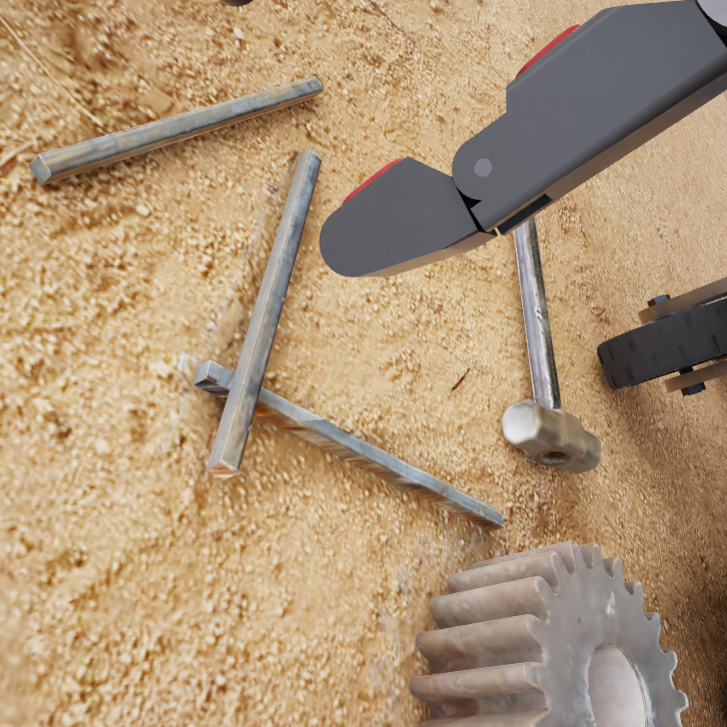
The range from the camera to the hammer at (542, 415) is 58.7 centimeters.
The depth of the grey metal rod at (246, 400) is 39.9 centimeters.
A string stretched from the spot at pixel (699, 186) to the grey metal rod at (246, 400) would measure 109.7 centimeters.
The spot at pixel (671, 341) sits 67.5 centimeters from the camera.
